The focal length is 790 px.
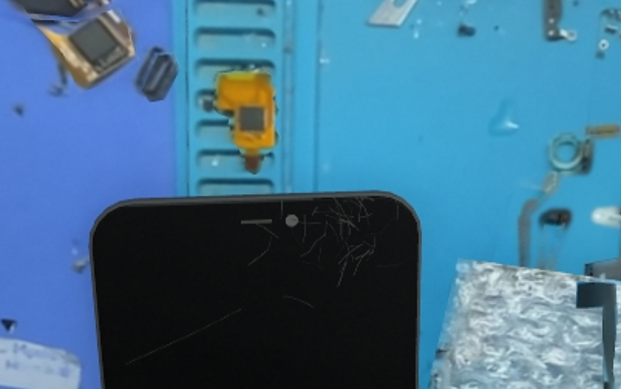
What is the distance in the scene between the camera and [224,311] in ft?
0.573

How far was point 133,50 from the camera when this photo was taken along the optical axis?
162 mm

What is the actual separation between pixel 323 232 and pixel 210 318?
0.032 meters

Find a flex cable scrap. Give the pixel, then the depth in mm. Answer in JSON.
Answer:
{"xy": [87, 50], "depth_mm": 161}

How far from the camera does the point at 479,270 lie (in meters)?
0.173

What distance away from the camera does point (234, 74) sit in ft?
0.533

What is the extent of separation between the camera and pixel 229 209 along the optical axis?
0.168 m

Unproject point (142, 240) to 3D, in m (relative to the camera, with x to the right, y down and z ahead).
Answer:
(-0.036, 0.010, 0.169)

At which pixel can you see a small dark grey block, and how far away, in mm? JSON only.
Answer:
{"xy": [169, 67], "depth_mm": 163}

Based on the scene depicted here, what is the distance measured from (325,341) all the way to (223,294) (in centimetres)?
2.6

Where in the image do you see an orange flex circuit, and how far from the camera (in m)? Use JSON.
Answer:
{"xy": [257, 118], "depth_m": 0.165}

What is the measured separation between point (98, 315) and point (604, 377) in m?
0.114

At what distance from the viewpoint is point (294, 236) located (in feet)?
0.561

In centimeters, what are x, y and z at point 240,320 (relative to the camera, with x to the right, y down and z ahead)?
(-1.6, 2.8, 17.5)

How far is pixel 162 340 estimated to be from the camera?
0.576 ft

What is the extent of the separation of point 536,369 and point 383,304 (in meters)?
0.040

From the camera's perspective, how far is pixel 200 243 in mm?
170
